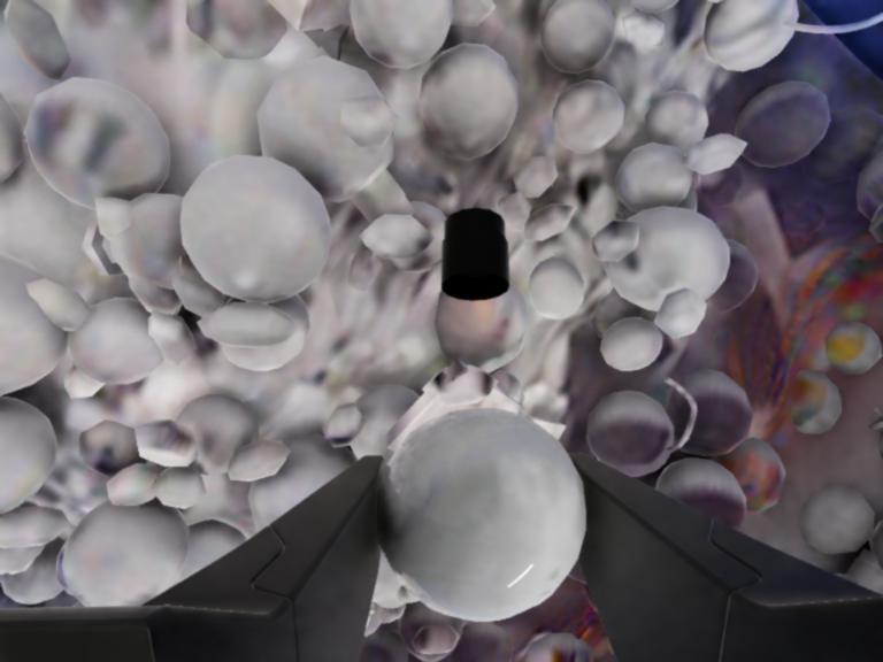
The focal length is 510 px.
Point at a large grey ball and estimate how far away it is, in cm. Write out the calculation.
Location: (481, 552)
Edge pixels: (481, 407), (481, 621)
Span in the image = 621 − 407 = 214 px
Real span ≈ 3.4 cm
Distance from the camera = focal length × real span ÷ span in the image = 510 × 3.4 ÷ 214 = 8.1 cm
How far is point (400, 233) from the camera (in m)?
0.116
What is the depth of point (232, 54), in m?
0.130
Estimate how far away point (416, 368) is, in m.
0.162
